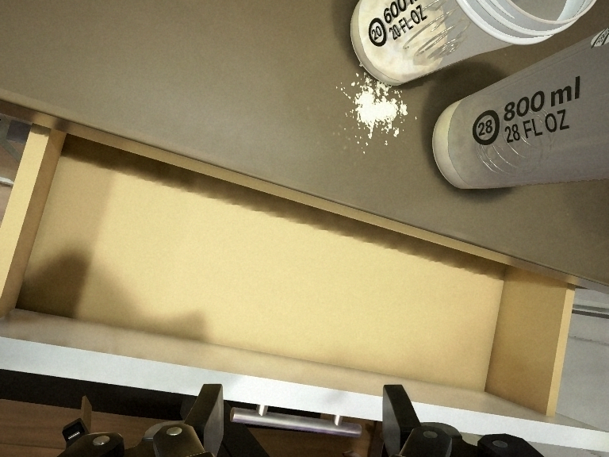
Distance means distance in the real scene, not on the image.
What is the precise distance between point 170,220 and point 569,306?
1.370ft

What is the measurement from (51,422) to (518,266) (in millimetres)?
1068

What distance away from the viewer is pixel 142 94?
29.6 cm

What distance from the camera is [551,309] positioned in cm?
53.8

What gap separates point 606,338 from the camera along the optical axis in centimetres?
83.0

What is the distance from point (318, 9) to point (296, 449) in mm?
1210

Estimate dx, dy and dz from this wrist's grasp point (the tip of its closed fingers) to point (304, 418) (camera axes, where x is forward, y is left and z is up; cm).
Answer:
(25.9, 0.0, -10.3)

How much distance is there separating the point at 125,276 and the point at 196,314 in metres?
0.073

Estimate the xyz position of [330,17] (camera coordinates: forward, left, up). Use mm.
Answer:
(343, -18, 144)

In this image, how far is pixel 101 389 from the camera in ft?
3.353

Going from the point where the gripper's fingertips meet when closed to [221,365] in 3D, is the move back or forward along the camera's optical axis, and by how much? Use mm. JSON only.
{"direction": "forward", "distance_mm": 182}

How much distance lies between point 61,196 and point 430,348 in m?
0.412

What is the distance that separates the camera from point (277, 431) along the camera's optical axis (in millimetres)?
1291

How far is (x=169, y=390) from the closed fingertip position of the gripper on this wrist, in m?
0.176

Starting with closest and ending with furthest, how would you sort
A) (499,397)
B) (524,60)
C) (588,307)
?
(524,60), (499,397), (588,307)

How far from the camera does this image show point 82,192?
17.30 inches

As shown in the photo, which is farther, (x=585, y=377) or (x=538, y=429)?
(x=585, y=377)

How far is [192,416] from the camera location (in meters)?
0.161

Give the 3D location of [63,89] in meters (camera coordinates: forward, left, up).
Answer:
(0.280, 0.134, 0.078)

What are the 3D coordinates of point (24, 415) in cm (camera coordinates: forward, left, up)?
(108.2, 60.3, -40.2)

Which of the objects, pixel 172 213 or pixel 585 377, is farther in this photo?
pixel 585 377

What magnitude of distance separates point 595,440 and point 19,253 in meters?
0.537

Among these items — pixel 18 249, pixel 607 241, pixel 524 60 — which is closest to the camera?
pixel 18 249

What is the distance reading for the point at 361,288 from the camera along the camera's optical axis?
53.8 centimetres

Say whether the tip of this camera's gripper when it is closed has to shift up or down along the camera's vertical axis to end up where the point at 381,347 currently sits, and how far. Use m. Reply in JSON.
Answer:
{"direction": "down", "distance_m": 0.061}

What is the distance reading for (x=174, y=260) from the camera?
46.7 cm

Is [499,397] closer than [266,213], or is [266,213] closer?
[266,213]
